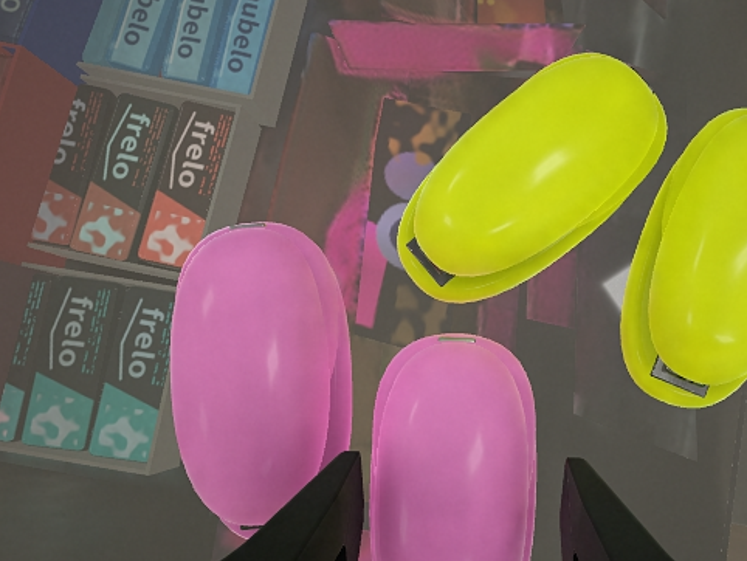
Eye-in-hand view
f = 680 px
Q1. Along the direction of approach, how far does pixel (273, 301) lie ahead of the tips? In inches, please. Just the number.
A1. 0.6

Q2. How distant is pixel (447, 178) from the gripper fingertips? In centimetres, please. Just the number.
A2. 5.2

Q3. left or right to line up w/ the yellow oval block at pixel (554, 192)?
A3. right

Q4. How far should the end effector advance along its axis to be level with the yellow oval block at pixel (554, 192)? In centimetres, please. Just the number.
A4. 2.5

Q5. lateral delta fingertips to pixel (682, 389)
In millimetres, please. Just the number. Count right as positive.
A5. 41

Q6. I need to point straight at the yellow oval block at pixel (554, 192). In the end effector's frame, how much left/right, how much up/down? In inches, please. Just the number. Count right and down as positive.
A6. 0.6, -1.7

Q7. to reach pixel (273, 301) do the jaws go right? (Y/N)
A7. N

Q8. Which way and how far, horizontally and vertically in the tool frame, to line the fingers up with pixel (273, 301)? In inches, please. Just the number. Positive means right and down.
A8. -1.3, -1.0

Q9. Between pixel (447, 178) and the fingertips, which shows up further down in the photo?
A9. the fingertips

